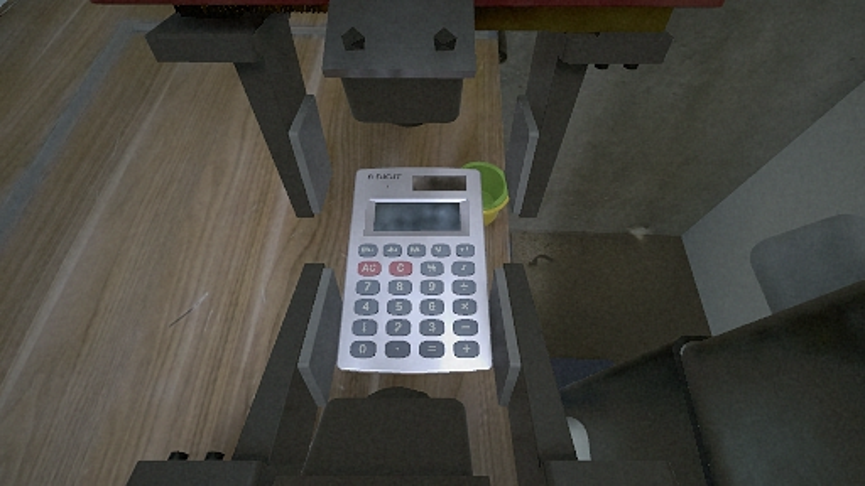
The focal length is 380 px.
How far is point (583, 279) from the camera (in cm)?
126.8
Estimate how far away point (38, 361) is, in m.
0.304
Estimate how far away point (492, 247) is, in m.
0.352
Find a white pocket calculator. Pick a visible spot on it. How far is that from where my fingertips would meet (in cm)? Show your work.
Where the fingertips would meet: pixel (414, 291), depth ≈ 13.9 cm
White pocket calculator: pixel (438, 233), depth ≈ 15.6 cm
Forward = object depth - fingertip depth = 15.6 - 13.9 = 1.7 cm
Right of the fingertips ≈ 0.9 cm
Down from the fingertips ≈ -2.1 cm
Straight-line distance = √(forward² + right² + down²) = √(1.7² + 0.9² + (-2.1)²) = 2.8 cm
